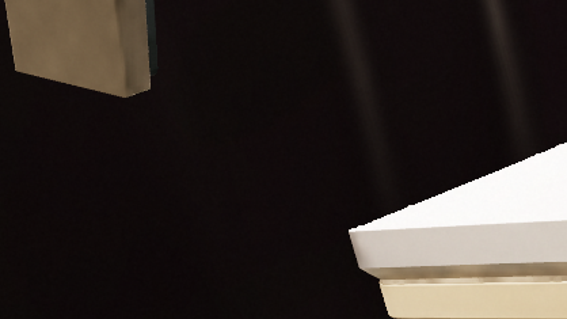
I need to know which is nearer the camera, the surface at (x=444, y=227) or the surface at (x=117, y=99).
A: the surface at (x=444, y=227) B: the surface at (x=117, y=99)
=> A
Camera distance of the surface at (x=261, y=308)?
A: 183 cm B: 303 cm
=> A
Find out if the surface at (x=547, y=272) is farther than 30 cm from the camera
A: No B: Yes
=> B
Distance from camera: which is greater, the surface at (x=497, y=75) or the surface at (x=29, y=189)?
A: the surface at (x=497, y=75) B: the surface at (x=29, y=189)
=> A
distance from camera to the surface at (x=512, y=94)?
A: 203 cm B: 111 cm
=> A
